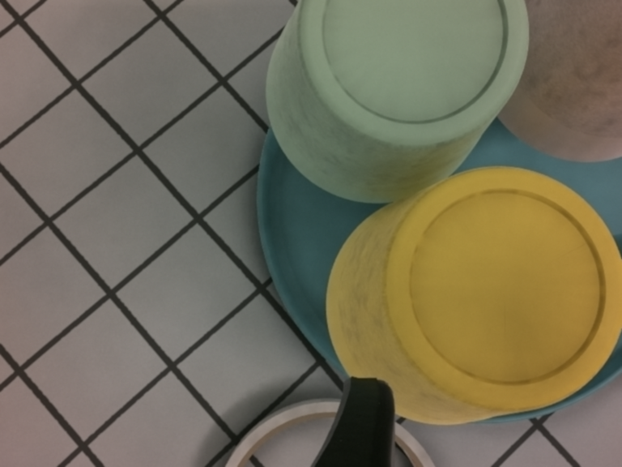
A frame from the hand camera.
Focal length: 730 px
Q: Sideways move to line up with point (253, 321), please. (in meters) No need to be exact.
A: 0.08 m left
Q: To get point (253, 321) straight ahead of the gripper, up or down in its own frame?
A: down
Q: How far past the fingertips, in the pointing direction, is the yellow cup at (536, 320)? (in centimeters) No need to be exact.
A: 5 cm
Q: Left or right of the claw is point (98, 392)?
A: left
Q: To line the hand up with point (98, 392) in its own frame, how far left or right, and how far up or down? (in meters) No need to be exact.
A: 0.14 m left; 0.09 m down
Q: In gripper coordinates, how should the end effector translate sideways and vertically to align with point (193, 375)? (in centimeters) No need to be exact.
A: 10 cm left; 9 cm down
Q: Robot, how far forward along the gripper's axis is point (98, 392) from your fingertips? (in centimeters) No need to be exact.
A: 15 cm
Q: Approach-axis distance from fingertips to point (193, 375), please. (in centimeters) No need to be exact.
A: 16 cm
